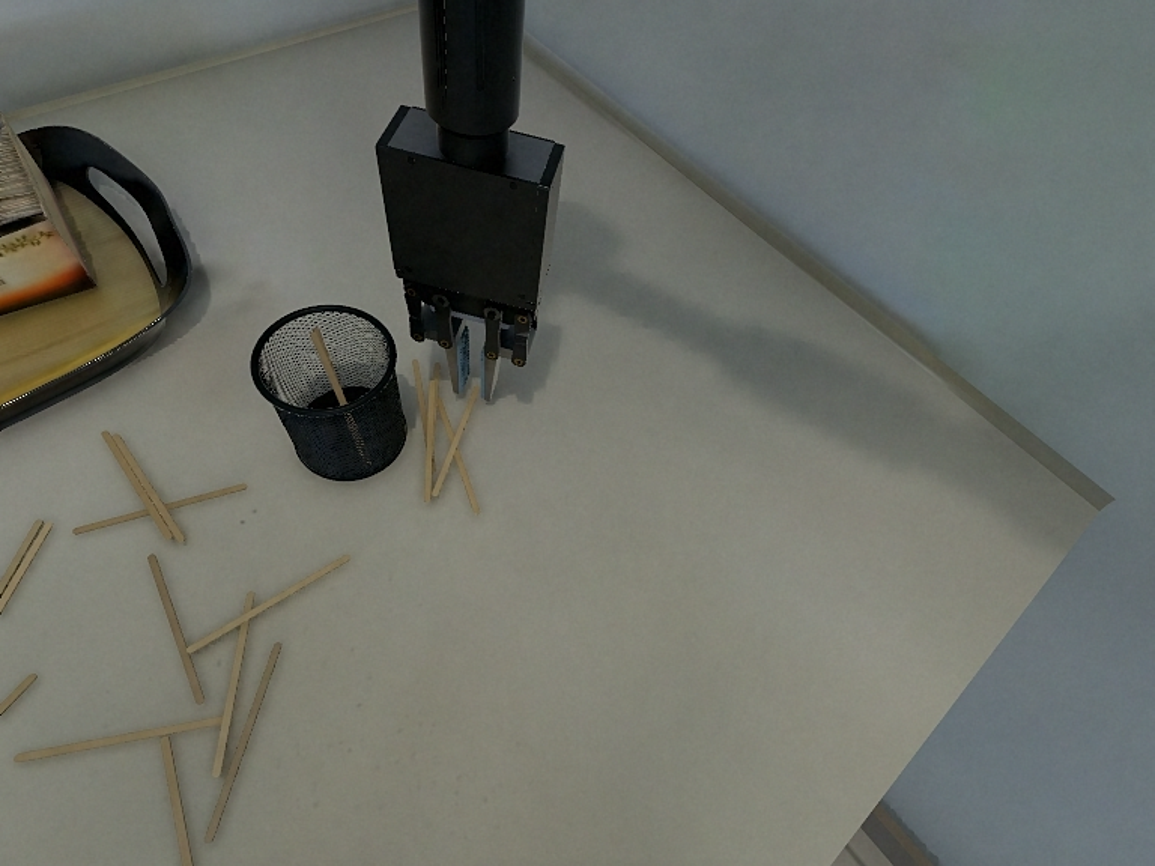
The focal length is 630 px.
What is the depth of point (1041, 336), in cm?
52.3
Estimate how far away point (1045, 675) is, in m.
0.701
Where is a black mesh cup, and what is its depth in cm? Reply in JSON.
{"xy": [342, 462], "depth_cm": 44.8}
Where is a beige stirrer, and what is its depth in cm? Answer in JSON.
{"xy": [170, 766], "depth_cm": 36.5}
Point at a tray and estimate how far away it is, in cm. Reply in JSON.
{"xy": [72, 351], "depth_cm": 49.4}
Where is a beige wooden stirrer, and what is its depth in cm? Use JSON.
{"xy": [161, 510], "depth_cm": 43.8}
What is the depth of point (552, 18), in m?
0.763
